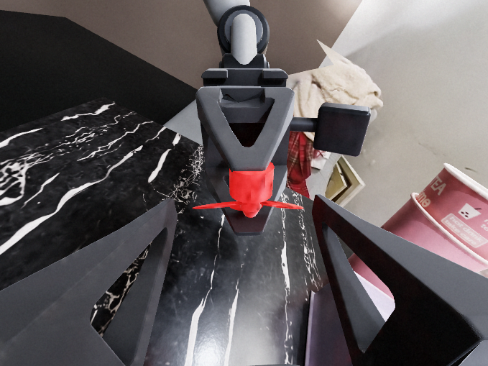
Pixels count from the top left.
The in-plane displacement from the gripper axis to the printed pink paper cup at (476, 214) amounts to 19.6 cm to the right and 5.0 cm down.
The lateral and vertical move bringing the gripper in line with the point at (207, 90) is 2.3 cm to the left and 4.9 cm up.
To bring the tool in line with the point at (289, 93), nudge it right.
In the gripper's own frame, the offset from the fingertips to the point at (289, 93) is 3.1 cm to the right, 4.7 cm up and 5.3 cm forward.
